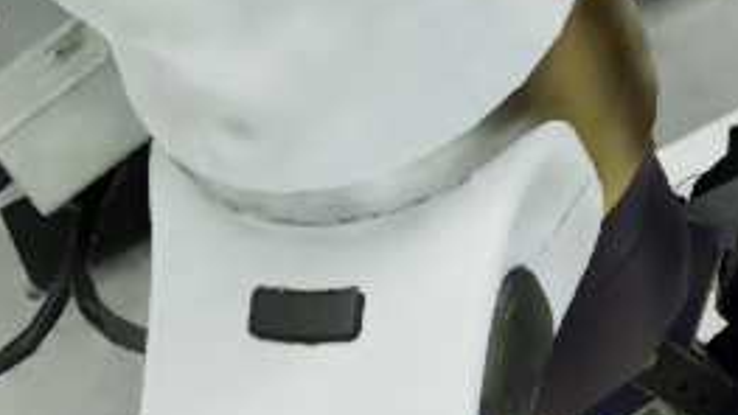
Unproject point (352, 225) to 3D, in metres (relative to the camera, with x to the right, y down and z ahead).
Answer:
(-0.003, 0.003, 0.359)

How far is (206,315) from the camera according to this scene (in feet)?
1.21

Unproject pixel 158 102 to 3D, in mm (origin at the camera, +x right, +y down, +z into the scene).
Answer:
(-35, -18, 356)

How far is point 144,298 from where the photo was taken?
5.177ft

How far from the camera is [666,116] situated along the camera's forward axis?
5.131 ft

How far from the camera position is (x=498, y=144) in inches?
13.93

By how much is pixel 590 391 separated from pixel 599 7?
0.303 feet

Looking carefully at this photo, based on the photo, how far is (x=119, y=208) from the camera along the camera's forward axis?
1.56m

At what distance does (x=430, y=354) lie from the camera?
1.144 feet

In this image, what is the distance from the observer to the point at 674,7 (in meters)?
1.59

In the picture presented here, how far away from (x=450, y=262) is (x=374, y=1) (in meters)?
0.05

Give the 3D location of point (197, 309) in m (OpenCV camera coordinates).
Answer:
(-0.030, 0.018, 0.369)

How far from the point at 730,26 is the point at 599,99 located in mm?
1235

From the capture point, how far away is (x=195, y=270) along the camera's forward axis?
37.1 centimetres

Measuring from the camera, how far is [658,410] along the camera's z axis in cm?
92.2
